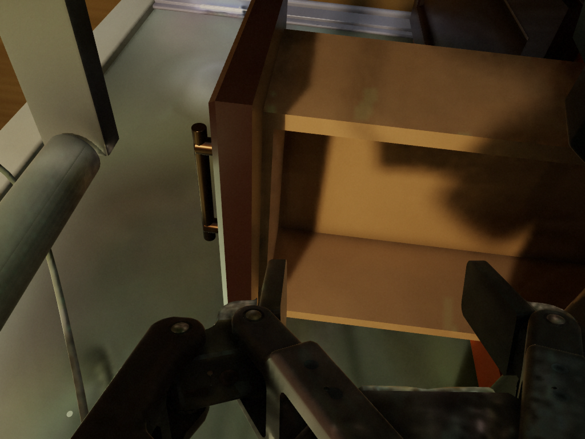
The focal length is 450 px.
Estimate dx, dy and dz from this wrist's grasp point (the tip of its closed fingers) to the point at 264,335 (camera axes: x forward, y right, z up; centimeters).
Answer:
(-6.1, -3.7, -0.5)

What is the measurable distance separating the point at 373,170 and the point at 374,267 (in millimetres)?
92

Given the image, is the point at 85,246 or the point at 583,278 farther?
the point at 85,246

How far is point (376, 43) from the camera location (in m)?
0.30

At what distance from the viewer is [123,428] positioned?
0.268 ft

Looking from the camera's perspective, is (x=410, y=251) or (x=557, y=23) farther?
(x=410, y=251)

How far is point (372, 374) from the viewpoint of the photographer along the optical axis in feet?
1.41

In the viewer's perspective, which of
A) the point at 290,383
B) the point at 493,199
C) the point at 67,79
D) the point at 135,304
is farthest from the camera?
the point at 135,304

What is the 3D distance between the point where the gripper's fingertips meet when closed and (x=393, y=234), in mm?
260

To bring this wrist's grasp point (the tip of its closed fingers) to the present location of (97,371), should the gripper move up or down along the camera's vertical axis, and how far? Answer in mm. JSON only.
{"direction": "down", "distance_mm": 117}

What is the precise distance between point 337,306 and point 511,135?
7.83 inches

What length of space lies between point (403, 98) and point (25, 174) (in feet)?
0.68

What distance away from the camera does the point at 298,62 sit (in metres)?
0.27

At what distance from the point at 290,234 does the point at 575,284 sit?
26.5 centimetres

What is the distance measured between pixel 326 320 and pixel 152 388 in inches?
11.56

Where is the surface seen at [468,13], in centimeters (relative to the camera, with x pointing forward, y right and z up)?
(52.0, 20.4, 23.9)

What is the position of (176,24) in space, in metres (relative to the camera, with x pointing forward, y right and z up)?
(0.908, -0.234, 0.394)

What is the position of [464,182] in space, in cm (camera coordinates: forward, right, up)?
(36.9, 14.2, 3.0)

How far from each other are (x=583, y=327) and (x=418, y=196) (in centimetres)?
26.8

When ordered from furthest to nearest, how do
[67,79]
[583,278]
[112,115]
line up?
[583,278] → [112,115] → [67,79]

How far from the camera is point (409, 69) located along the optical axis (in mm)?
276

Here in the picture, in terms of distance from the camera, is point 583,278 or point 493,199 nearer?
point 493,199

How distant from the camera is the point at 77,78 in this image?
0.779ft

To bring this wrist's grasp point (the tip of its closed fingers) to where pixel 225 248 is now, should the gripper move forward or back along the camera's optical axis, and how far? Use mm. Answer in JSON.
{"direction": "forward", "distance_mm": 92}

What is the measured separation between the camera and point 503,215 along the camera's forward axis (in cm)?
39.2

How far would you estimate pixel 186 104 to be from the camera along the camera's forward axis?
71.6cm

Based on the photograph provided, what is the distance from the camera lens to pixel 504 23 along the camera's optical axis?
42.6cm
